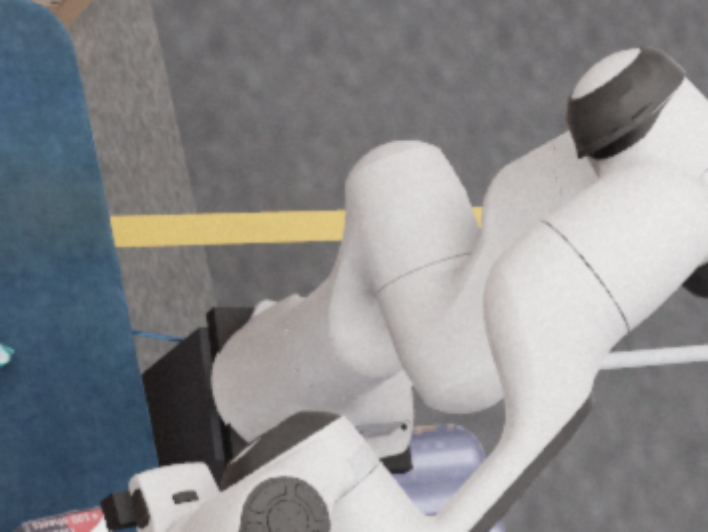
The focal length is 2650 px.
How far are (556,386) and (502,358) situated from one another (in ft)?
0.16

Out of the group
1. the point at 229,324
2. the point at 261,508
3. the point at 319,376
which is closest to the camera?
the point at 261,508

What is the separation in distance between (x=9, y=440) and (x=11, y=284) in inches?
6.37

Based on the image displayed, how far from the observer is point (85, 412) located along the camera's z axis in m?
2.58

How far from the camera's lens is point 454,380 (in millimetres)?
2341

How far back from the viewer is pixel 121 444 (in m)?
2.59

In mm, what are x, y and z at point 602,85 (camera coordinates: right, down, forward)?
(197, -143, 2104)

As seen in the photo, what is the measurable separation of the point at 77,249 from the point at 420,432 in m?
0.68

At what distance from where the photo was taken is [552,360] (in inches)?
79.24

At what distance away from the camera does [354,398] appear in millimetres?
2552

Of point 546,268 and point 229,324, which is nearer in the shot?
point 546,268

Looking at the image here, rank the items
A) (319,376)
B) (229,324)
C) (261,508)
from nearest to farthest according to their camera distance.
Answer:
(261,508), (319,376), (229,324)

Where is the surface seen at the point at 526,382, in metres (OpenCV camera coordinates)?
(0.131, 0.088, 2.018)

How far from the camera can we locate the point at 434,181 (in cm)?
237.7

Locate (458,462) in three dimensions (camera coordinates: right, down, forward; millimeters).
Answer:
(124, 235, 3169)

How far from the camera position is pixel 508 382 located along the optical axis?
6.672ft

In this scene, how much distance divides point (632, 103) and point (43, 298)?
0.76m

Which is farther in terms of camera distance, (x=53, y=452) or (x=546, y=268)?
(x=53, y=452)

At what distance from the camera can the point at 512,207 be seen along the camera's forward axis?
7.482ft

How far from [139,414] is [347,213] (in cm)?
34.5

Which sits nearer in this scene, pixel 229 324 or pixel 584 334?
pixel 584 334

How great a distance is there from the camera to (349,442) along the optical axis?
201.2 cm

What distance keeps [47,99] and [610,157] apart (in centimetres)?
78.8
